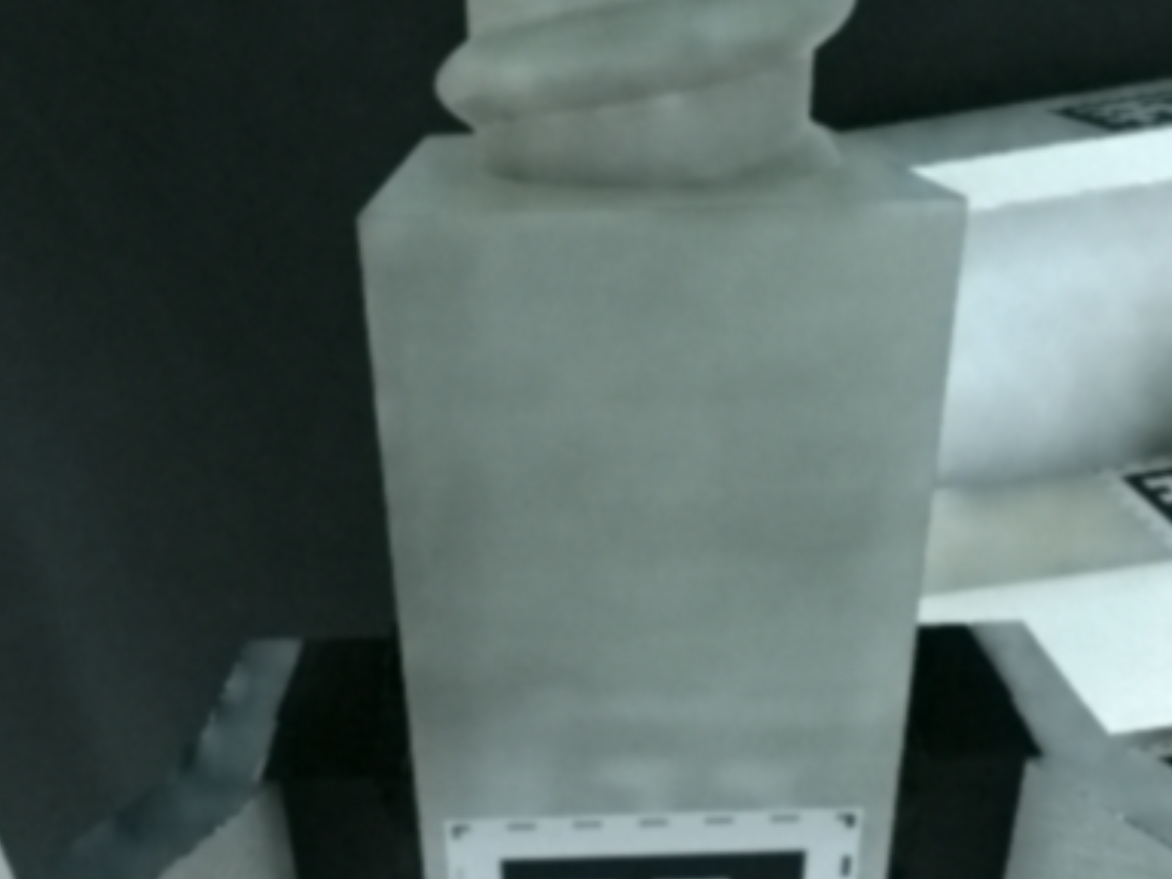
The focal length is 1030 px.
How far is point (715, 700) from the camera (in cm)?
6.1
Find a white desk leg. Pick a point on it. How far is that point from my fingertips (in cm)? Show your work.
Where the fingertips would meet: pixel (635, 704), depth ~ 8.4 cm
White desk leg: pixel (660, 276), depth ~ 5.1 cm
Forward = object depth - fingertip depth = 5.1 - 8.4 = -3.3 cm
Right of the fingertips ~ -0.1 cm
Down from the fingertips ~ -3.0 cm
Distance = sqrt(forward**2 + right**2 + down**2) = sqrt((-3.3)**2 + (-0.1)**2 + (-3.0)**2) = 4.5 cm
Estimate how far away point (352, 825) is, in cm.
6.5
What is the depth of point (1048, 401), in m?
0.17
